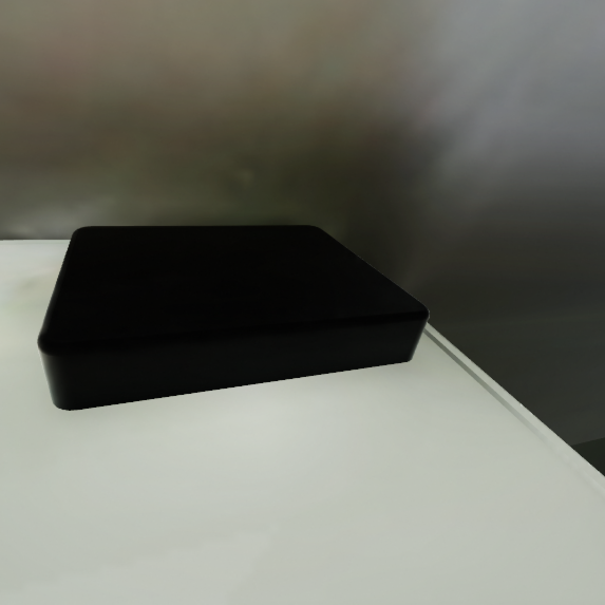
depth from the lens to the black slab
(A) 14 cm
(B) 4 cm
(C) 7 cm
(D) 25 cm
A
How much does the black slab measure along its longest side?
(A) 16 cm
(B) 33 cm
A
